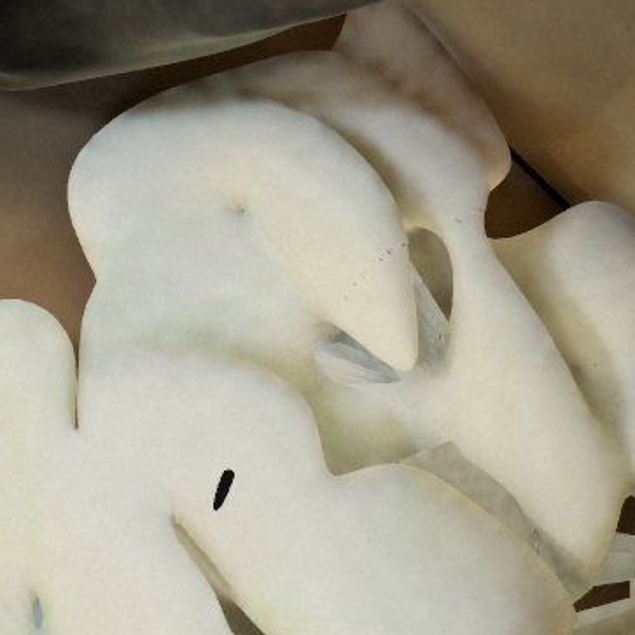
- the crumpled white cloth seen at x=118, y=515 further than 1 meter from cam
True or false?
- False
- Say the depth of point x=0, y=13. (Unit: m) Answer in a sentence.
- The distance between the camera and point x=0, y=13 comes out to 0.718 meters.
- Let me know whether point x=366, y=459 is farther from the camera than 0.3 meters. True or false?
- True
